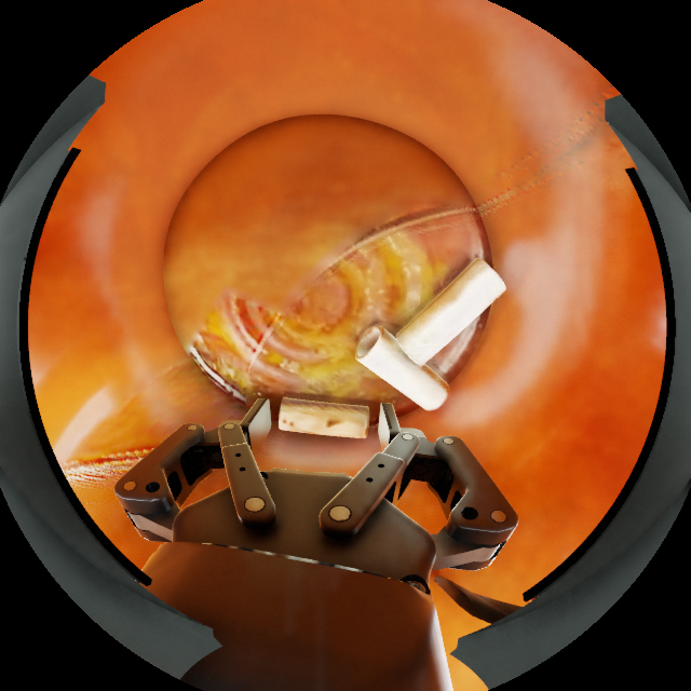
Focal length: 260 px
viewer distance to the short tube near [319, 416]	157 mm
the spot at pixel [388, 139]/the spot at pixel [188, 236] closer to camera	the spot at pixel [388, 139]
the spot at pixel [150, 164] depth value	66 mm
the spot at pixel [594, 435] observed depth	63 mm
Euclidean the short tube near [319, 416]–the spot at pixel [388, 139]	159 mm
